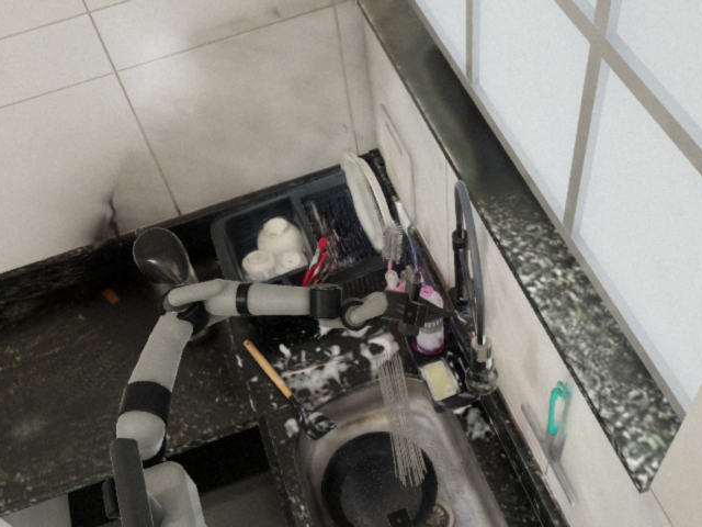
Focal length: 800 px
Euclidean the surface at (127, 288)–the bottle brush at (392, 240) = 0.78 m.
sensor-to-surface at (253, 47) distance = 1.84 m.
the black dish drying rack at (231, 232) compared to the spatula at (318, 424), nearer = The spatula.
closer one (the black sink caddy at (455, 368), the surface at (201, 258)) = The black sink caddy at (455, 368).
camera-to-bottle brush at (392, 240) distance = 1.88 m.
the surface at (312, 86) observed depth = 1.98 m.
